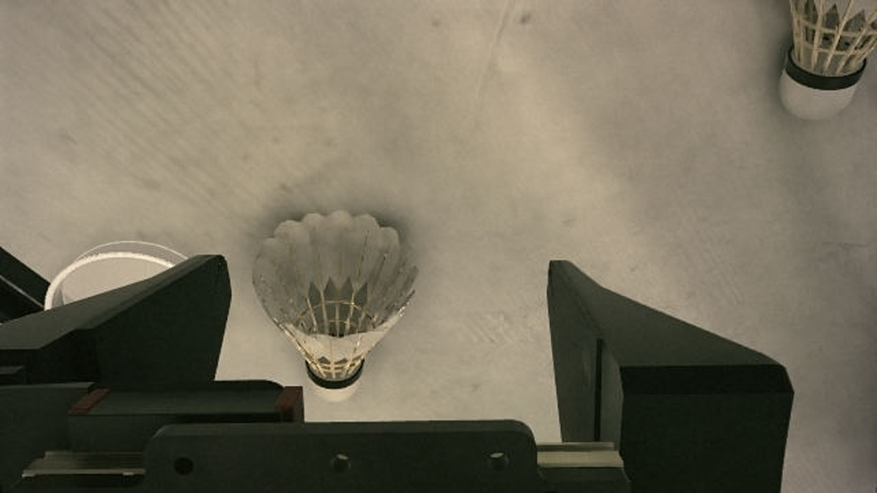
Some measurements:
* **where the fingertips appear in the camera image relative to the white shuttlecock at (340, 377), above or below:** Above.
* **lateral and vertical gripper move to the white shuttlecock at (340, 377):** 1.2 inches left, then 2.5 inches down.
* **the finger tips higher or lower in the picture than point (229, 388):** Higher.
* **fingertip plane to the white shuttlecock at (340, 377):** 4.4 inches.
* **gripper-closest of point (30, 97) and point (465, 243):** Point (465, 243).
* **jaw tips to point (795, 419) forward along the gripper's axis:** 7.8 inches.
